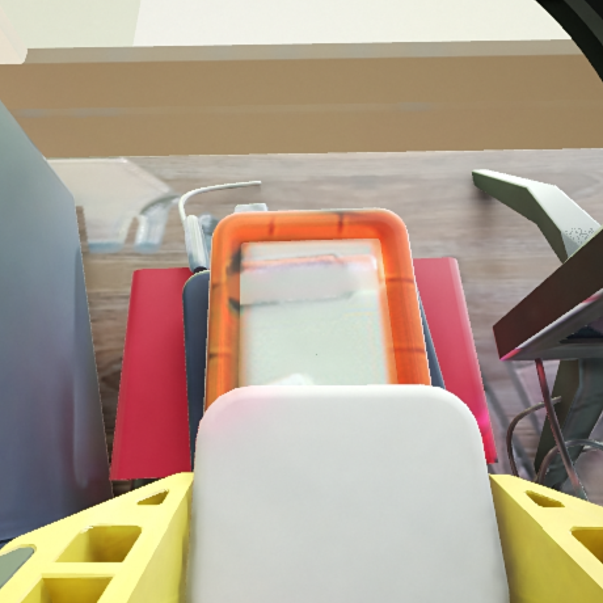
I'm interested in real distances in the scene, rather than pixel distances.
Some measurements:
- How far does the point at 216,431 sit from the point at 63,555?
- 3.4 centimetres
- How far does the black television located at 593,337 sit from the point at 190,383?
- 16.6 centimetres
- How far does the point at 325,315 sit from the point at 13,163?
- 16.3 centimetres
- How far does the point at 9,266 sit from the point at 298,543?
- 15.5 centimetres
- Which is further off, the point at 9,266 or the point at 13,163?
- The point at 13,163 is the farther one.
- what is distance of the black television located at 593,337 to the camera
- It's 18.2 centimetres away.
